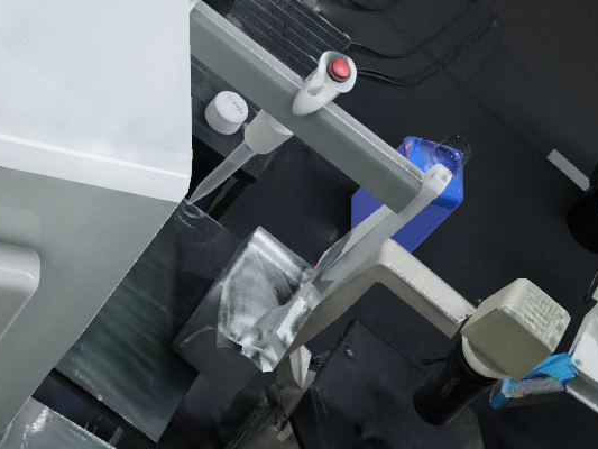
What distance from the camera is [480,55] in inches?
115.04

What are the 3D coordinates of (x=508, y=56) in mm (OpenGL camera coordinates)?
(267, 213, -2987)

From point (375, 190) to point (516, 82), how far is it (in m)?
0.940

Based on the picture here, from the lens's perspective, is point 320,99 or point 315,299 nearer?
point 320,99

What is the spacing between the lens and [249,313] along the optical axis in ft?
7.263

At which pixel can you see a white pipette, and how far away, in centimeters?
[329,74], 203.6 centimeters

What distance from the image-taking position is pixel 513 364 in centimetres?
215.8

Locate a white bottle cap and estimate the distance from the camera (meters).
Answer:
(228, 117), 2.445 meters

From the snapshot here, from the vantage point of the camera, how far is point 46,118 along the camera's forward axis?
69.50 inches

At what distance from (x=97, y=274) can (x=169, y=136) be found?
0.140 metres

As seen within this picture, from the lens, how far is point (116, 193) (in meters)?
1.776

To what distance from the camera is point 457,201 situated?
2.588m

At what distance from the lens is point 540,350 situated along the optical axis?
2.130 metres

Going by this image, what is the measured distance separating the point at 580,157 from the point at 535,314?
85.1 cm

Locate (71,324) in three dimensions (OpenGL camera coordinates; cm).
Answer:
(-18.8, -8.3, -194.0)

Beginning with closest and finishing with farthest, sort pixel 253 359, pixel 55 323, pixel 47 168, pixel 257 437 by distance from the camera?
1. pixel 47 168
2. pixel 55 323
3. pixel 253 359
4. pixel 257 437

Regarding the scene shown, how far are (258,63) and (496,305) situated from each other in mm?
321

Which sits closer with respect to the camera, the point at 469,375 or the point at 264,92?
the point at 264,92

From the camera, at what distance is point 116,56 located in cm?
182.6
